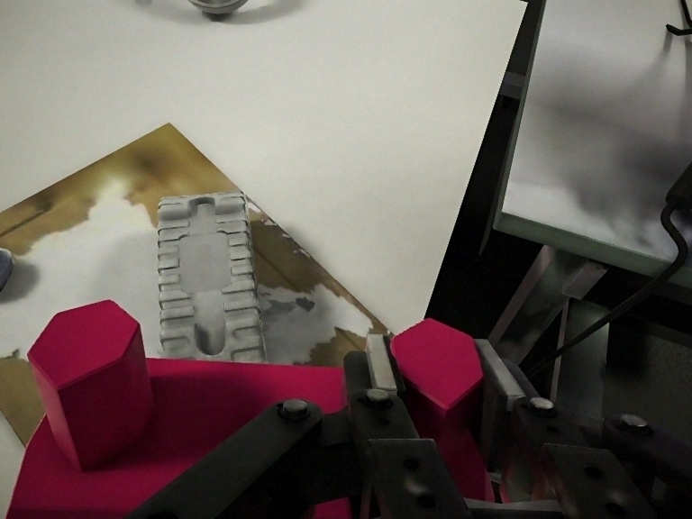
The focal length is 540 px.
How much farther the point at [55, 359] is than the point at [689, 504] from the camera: 0.032 m.
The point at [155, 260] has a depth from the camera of 0.378 m.
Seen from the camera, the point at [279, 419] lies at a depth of 0.112 m.
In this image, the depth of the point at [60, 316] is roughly 0.152 m.
